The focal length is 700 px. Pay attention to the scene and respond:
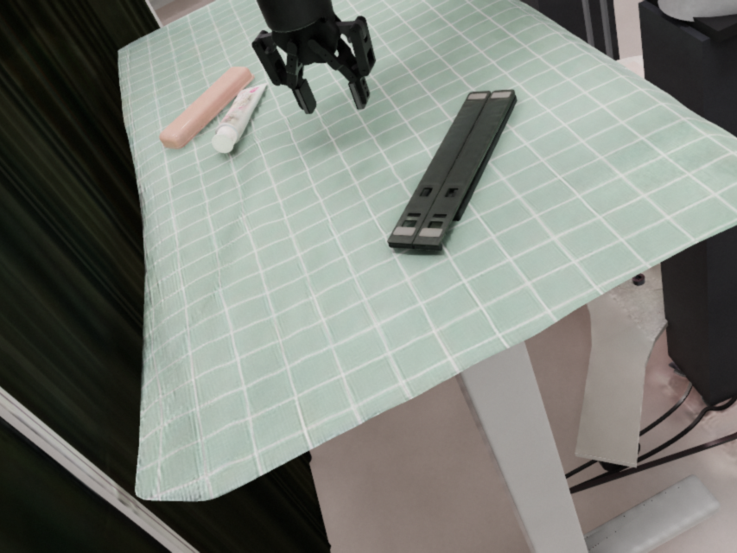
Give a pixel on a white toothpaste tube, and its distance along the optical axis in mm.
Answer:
[244,96], 1080 mm

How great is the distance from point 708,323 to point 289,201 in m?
0.734

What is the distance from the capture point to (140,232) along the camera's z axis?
5.508 feet

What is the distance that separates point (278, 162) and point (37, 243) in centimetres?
32.1

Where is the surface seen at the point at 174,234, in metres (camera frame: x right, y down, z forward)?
(-0.250, -0.054, 0.903)

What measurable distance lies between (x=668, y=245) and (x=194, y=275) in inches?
20.22

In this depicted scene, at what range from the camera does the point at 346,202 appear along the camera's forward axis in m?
0.824

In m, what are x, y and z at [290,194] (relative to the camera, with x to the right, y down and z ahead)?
(-0.097, -0.102, 0.878)

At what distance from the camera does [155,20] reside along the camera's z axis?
64.23 inches

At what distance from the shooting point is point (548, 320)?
60.5 cm

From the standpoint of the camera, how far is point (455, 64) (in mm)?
962

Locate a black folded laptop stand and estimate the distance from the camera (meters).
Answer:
(476, 142), 0.793 meters

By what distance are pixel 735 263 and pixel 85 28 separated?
1.323 metres

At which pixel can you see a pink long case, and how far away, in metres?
[213,95], 1.104 metres

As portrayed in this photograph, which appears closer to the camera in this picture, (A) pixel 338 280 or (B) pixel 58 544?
(B) pixel 58 544

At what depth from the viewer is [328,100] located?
1.013 m

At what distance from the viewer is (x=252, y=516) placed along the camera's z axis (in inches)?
41.21

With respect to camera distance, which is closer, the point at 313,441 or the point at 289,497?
the point at 313,441

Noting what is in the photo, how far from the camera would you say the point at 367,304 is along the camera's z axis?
69.5 centimetres

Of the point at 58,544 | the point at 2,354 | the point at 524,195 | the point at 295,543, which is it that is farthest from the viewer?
the point at 295,543
